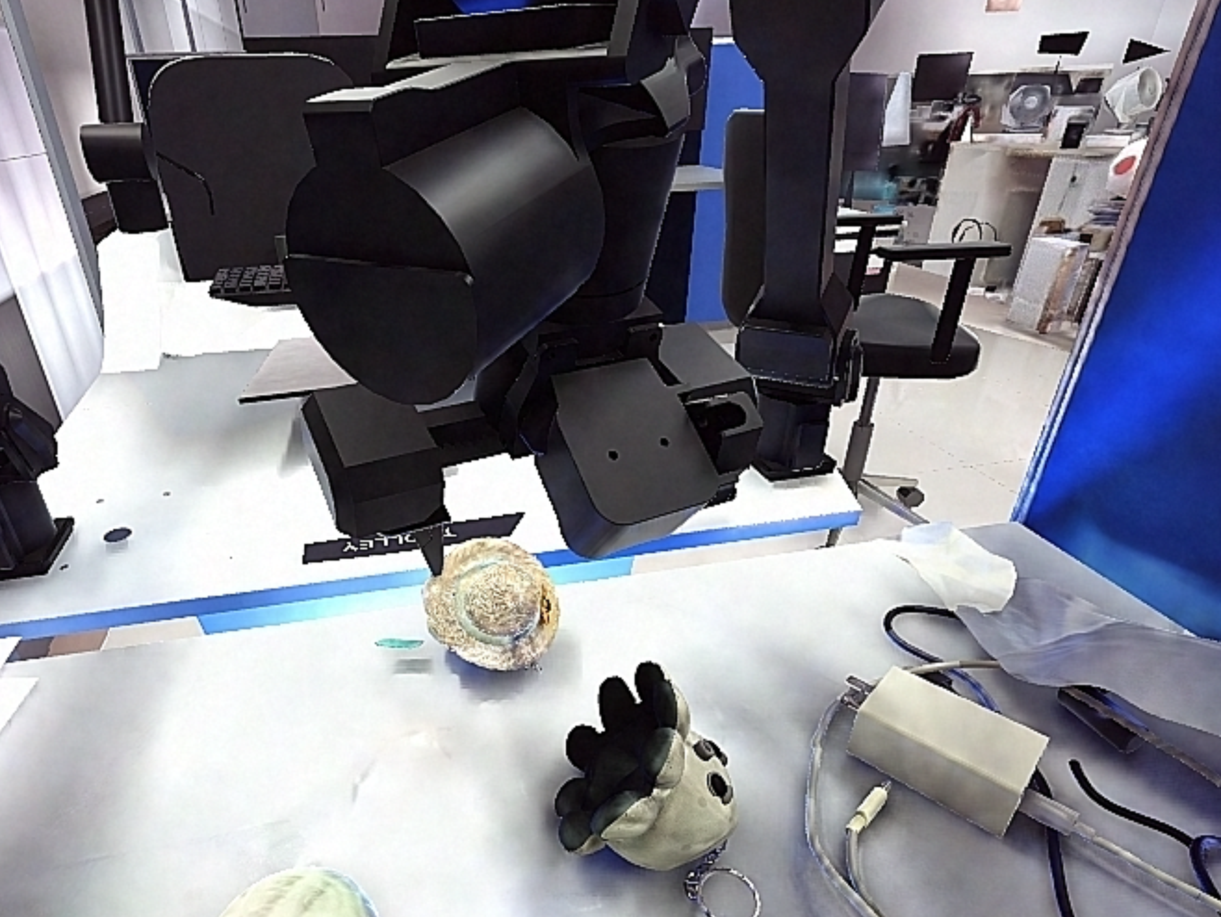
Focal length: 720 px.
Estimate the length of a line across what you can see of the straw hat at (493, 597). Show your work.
Real span: about 7.2 cm
Edge pixels: (469, 661), (514, 544)
Span in the image = sqrt((514 - 469)^2 + (661 - 544)^2) = 125 px
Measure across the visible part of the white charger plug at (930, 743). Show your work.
Real span: about 4.9 cm
Edge pixels: (910, 786), (954, 694)
Span in the image = sqrt((954 - 910)^2 + (786 - 694)^2) = 102 px
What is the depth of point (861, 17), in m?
0.353
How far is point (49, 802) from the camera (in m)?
0.341
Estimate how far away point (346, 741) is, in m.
0.368
